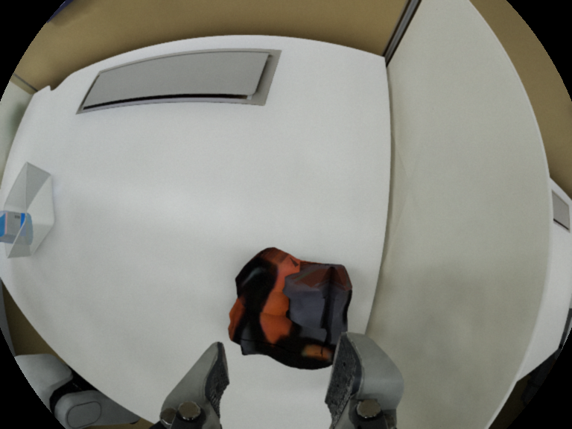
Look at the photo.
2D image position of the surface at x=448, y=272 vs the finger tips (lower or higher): Higher.
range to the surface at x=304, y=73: 294 millimeters.
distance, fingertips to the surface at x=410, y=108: 315 millimeters.
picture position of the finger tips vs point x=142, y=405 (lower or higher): Higher.
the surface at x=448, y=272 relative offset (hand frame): 139 millimeters to the right / 13 millimeters up / 41 millimeters forward.
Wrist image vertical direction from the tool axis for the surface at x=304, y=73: Up.
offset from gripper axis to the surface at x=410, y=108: 179 millimeters to the right / 182 millimeters up.
